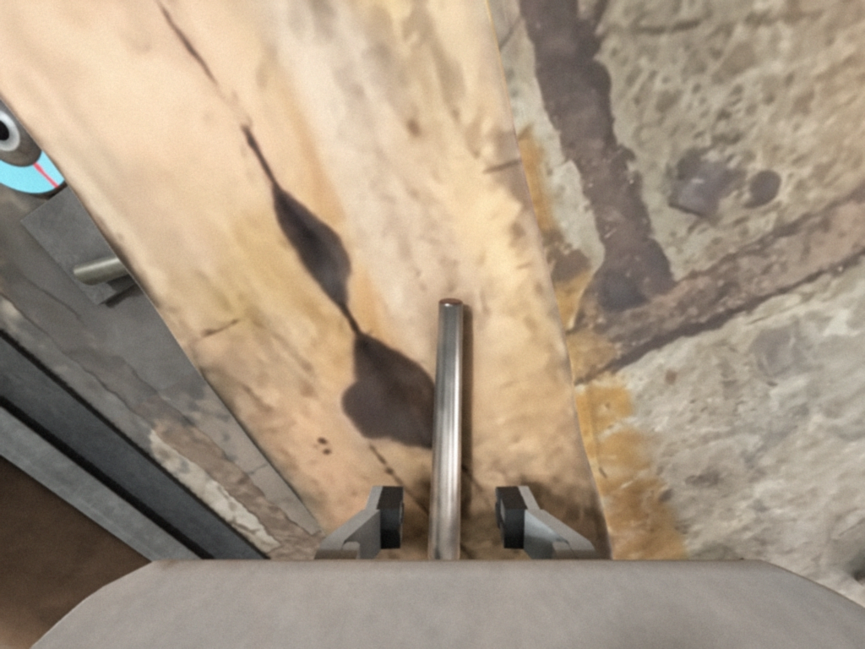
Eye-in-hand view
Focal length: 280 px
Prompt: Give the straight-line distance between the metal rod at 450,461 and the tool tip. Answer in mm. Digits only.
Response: 16

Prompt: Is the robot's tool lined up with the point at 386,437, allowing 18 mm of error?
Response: No.

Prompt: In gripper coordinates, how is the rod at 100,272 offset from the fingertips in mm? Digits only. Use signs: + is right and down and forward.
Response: [-284, -116, +112]

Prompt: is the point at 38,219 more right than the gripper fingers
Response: No.

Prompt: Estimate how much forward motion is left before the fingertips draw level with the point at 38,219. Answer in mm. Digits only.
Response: 117

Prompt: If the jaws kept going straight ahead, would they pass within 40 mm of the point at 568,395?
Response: No.

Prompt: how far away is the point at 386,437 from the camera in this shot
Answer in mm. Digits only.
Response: 156

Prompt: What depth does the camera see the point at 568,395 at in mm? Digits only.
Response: 144

